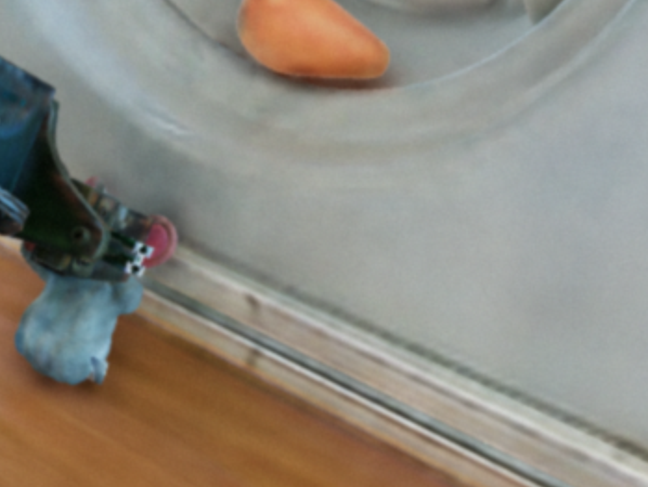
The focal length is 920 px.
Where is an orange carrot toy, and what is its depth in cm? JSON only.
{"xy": [292, 30], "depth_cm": 31.5}
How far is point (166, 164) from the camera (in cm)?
33.5
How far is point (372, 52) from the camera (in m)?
0.322
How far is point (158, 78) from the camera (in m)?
0.342
